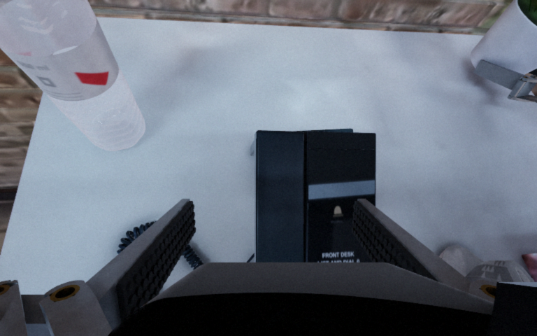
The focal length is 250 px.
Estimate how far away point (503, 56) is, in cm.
39.1
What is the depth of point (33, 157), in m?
0.289
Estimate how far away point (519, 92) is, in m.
0.356
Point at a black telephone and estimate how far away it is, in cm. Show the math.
Pixel: (283, 191)
Endpoints: (254, 196), (304, 196)
Size in pixels = 304 - 254 = 50 px
Real size ≈ 4.6 cm
Distance from the camera = focal length × real size / size in pixels = 250 × 4.6 / 50 = 23.0 cm
